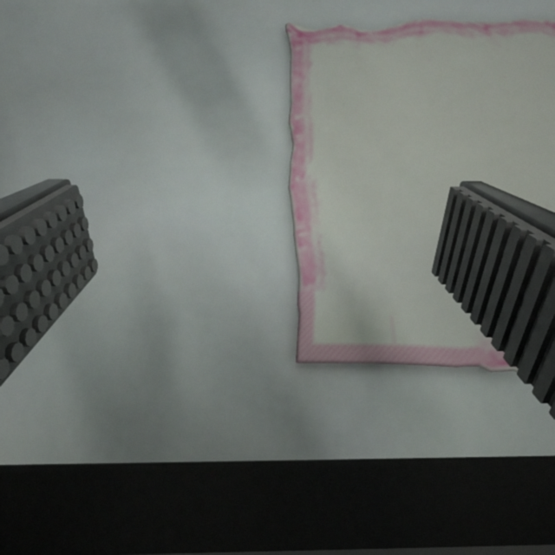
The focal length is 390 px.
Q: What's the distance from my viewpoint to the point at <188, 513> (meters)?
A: Approximately 0.021m.
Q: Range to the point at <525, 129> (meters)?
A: It's roughly 0.223m from the lens.
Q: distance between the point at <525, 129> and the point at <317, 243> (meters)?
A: I get 0.142m.
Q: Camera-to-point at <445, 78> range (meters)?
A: Roughly 0.239m from the viewpoint.
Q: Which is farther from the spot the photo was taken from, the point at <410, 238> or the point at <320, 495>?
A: The point at <410, 238> sits farther back.
